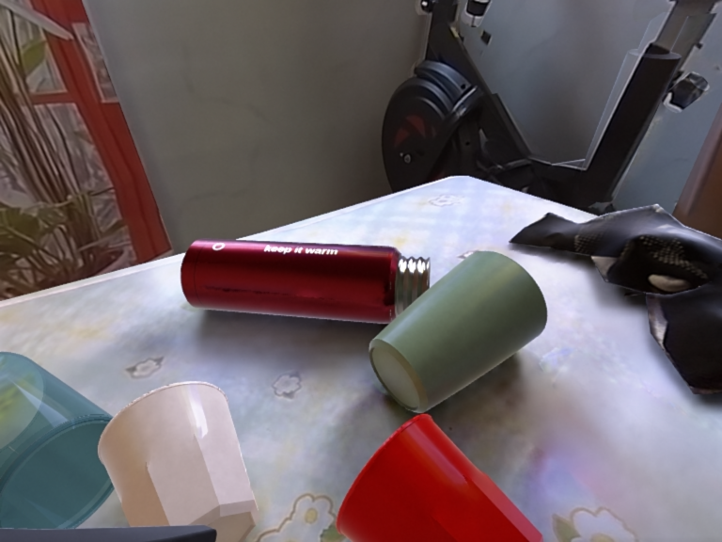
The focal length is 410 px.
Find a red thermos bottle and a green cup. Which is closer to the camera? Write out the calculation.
Red thermos bottle: at (365, 281), depth ≈ 29.7 cm
Green cup: at (475, 303), depth ≈ 24.5 cm
Depths: 24.5 < 29.7
Closer to the camera: green cup
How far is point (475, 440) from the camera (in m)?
0.237
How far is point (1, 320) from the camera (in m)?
0.373
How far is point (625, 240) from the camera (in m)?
0.357
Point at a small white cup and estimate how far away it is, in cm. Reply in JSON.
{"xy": [153, 455], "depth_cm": 18.0}
